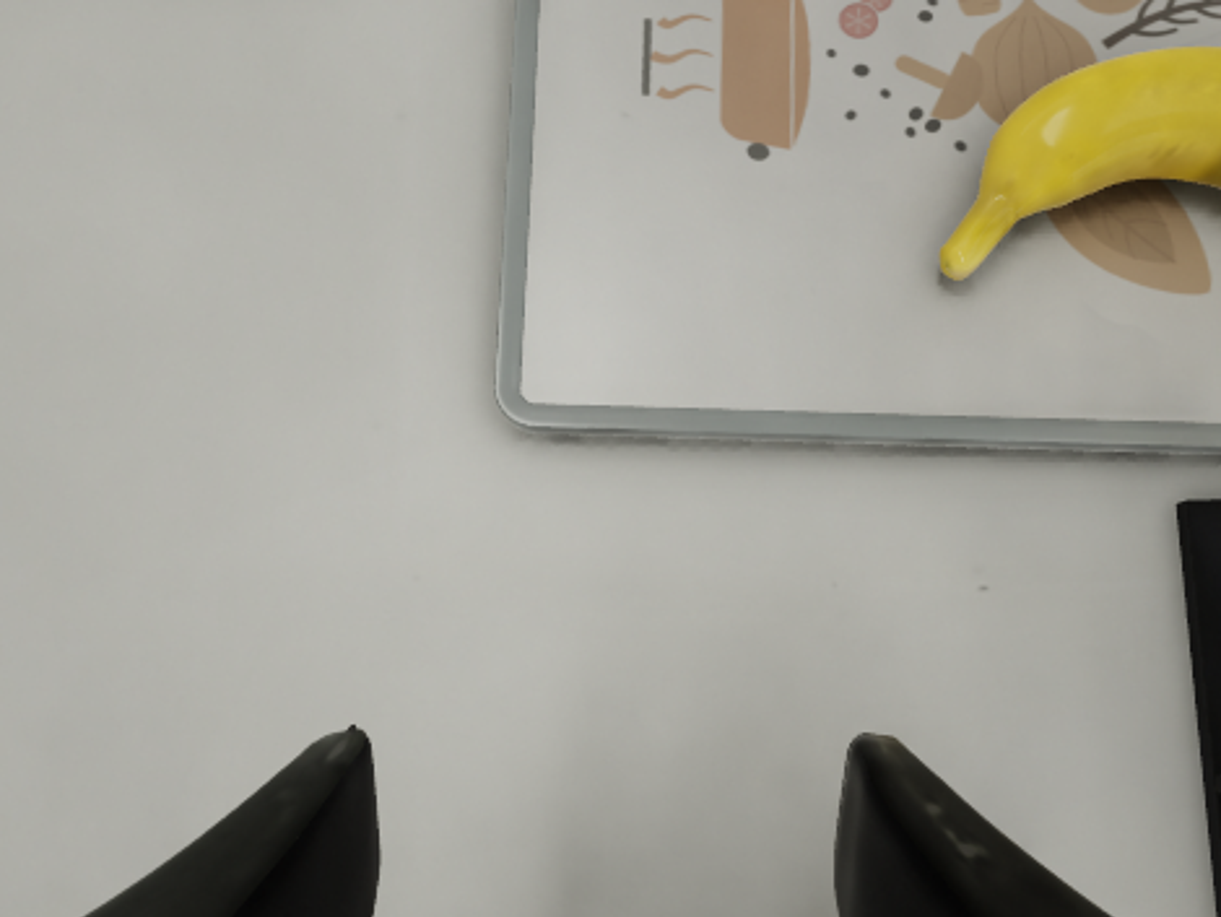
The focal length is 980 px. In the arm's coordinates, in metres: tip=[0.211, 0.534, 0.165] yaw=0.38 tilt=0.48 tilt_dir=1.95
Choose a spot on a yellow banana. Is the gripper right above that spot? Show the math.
Yellow banana: at (1107, 141)
Spot straight below the gripper: (611, 714)
Gap right in the image ≈ 0.133 m
Gap up in the image ≈ 0.153 m
Image right, in the arm's axes = (cos(yaw), sin(yaw)) = (cos(0.38), sin(0.38)) = (0.929, 0.371)
Image up, in the arm's axes = (-sin(yaw), cos(yaw)) = (-0.371, 0.929)
Move = gap right × image right + gap up × image up = 0.133 × (0.929, 0.371) + 0.153 × (-0.371, 0.929) = (0.067, 0.191) m
Goal = tip + move = (0.211, 0.534) + (0.067, 0.191) = (0.278, 0.725) m
Distance to move = √(0.067² + 0.191²) = 0.202 m
Lined up (within 0.02 m)? 0.202 ≥ 0.02, so no
